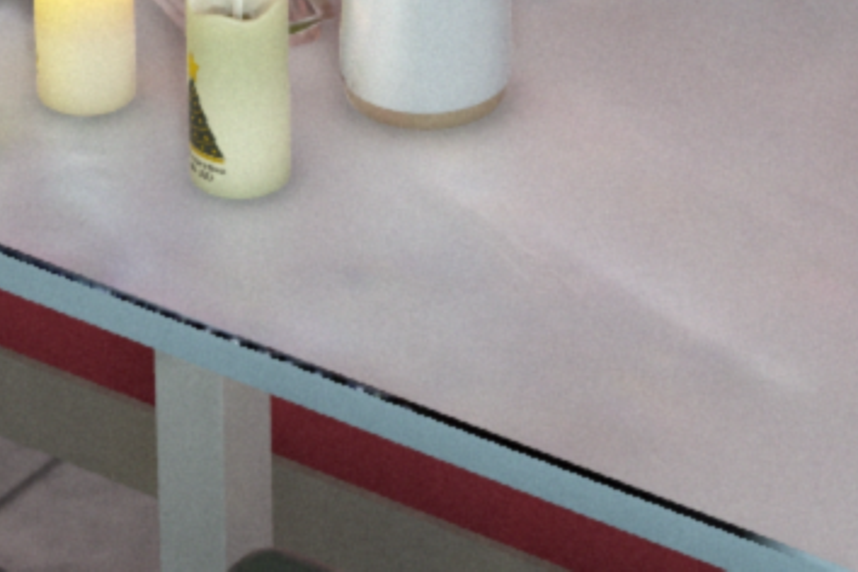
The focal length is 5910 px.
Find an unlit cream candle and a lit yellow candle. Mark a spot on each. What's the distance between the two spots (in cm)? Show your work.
Unlit cream candle: at (231, 66), depth ≈ 299.3 cm
Lit yellow candle: at (93, 44), depth ≈ 308.4 cm
Gap in the image plane ≈ 7.5 cm
Depth gap = 308.4 - 299.3 = 9.1 cm
Distance = sqrt(gap in the image plane^2 + depth gap^2) = sqrt(7.5^2 + 9.1^2) = 11.8 cm
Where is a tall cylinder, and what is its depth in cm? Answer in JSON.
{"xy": [432, 54], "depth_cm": 306.5}
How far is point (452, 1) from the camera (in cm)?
305.3
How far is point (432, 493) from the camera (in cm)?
409.7
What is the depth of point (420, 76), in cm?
307.1
